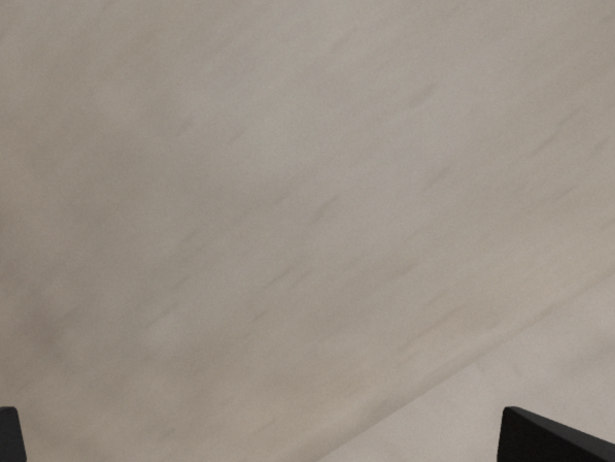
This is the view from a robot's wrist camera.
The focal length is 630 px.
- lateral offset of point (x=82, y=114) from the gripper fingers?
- left 50 mm
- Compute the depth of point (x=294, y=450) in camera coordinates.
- about 208 mm
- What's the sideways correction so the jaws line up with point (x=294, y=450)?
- right 5 mm
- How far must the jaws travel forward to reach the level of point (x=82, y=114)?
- about 63 mm
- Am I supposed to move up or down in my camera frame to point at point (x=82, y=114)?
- up
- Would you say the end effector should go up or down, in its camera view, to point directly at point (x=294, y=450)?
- down
